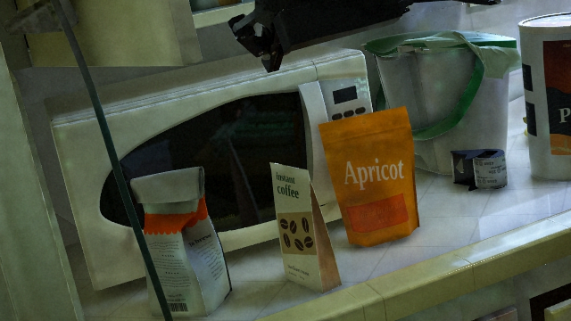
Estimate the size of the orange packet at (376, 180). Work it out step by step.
Real size ~ 18.0 cm
Edges: (361, 115), (391, 240)
Size in the image = sqrt((391 - 361)**2 + (240 - 115)**2) = 129 px
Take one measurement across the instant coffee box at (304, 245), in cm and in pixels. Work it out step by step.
Real size ~ 16.4 cm
Edges: (284, 165), (316, 291)
Size in the image = sqrt((316 - 284)**2 + (291 - 165)**2) = 130 px
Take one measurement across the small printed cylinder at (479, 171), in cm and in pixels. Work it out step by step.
Real size ~ 6.7 cm
Edges: (478, 148), (480, 188)
Size in the image = sqrt((480 - 478)**2 + (188 - 148)**2) = 40 px
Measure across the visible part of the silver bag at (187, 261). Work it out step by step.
Real size ~ 18.5 cm
Edges: (166, 172), (201, 317)
Size in the image = sqrt((201 - 166)**2 + (317 - 172)**2) = 149 px
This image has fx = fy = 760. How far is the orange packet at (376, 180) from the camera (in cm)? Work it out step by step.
Distance = focal length * real size / size in the image = 760 * 18.0 / 129 = 106.0 cm
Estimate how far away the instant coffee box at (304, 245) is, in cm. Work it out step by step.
Distance = focal length * real size / size in the image = 760 * 16.4 / 130 = 95.9 cm
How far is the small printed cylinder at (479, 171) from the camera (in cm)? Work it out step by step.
Distance = focal length * real size / size in the image = 760 * 6.7 / 40 = 127.3 cm
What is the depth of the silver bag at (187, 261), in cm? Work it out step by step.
Distance = focal length * real size / size in the image = 760 * 18.5 / 149 = 94.4 cm
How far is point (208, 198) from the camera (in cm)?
106.9
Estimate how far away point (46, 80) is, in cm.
126.9
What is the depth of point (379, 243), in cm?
106.5
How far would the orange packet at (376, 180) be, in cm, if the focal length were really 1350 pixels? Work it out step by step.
Distance = focal length * real size / size in the image = 1350 * 18.0 / 129 = 188.4 cm
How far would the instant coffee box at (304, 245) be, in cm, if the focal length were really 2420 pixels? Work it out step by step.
Distance = focal length * real size / size in the image = 2420 * 16.4 / 130 = 305.3 cm
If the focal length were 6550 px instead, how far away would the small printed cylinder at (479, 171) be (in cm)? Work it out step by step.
Distance = focal length * real size / size in the image = 6550 * 6.7 / 40 = 1097.1 cm
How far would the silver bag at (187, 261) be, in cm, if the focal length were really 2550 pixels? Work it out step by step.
Distance = focal length * real size / size in the image = 2550 * 18.5 / 149 = 316.6 cm
